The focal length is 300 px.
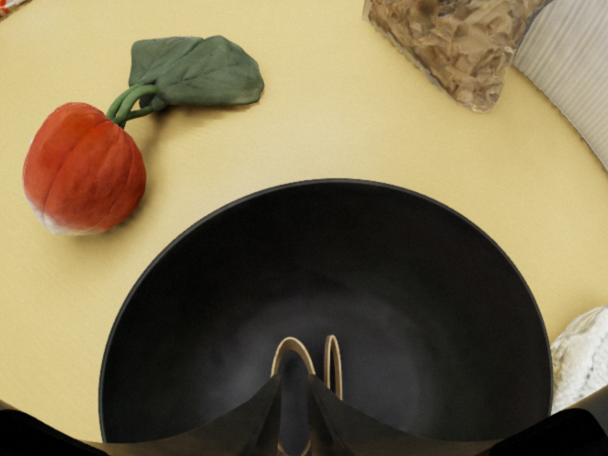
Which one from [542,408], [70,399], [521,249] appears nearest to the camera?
[542,408]

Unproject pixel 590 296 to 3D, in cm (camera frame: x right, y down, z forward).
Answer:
(23.9, 5.9, 16.7)

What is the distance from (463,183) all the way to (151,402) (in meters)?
0.225

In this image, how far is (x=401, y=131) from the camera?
0.680ft

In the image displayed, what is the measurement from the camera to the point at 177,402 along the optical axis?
4.35 inches

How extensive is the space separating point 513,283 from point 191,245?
0.126 meters

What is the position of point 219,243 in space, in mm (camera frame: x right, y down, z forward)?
(-32, 6, 111)

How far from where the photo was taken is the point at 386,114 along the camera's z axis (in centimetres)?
21.3

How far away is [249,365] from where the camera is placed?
138mm

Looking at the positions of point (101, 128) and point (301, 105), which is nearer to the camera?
point (101, 128)

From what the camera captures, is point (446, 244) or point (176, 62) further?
point (176, 62)

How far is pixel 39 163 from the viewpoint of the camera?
0.108 meters

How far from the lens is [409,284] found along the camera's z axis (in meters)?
0.143

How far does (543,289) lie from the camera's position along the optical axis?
168mm

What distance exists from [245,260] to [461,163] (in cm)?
17.1

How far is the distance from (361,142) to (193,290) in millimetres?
146

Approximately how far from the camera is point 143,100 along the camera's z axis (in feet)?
0.605
